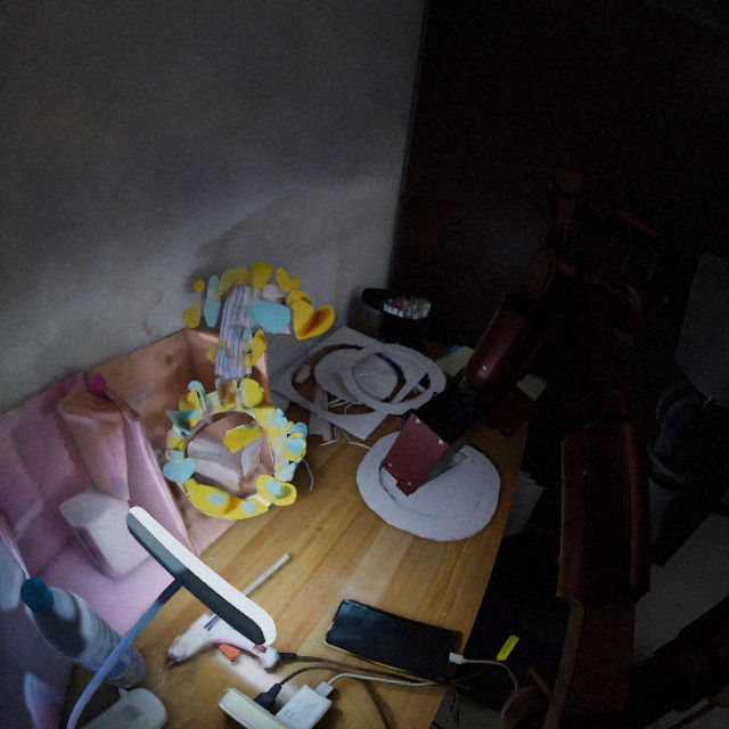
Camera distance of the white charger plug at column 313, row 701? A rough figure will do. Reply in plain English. In camera coordinates, the white charger plug at column 313, row 701 has a depth of 29 centimeters.
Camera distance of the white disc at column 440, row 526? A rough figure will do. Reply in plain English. In camera coordinates, the white disc at column 440, row 526 has a depth of 57 centimeters.
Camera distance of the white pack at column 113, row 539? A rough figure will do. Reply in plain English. In camera coordinates, the white pack at column 113, row 539 has a depth of 37 centimeters.
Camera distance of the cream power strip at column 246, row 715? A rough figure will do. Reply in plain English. In camera coordinates, the cream power strip at column 246, row 715 has a depth of 25 centimeters.
